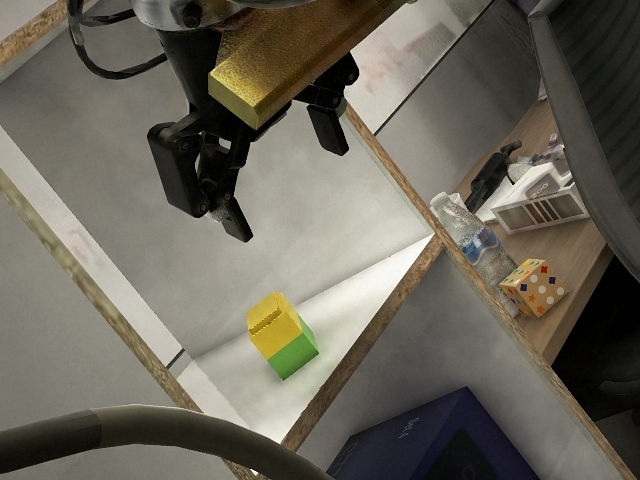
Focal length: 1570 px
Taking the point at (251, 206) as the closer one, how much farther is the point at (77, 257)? 1.1 m.
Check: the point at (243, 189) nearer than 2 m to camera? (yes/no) Yes.
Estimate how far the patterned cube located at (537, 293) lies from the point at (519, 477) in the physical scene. 0.9 m.
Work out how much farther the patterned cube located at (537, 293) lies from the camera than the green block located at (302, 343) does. 1.0 m.
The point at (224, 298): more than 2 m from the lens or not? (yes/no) No.
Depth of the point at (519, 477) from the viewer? 1.2 m.
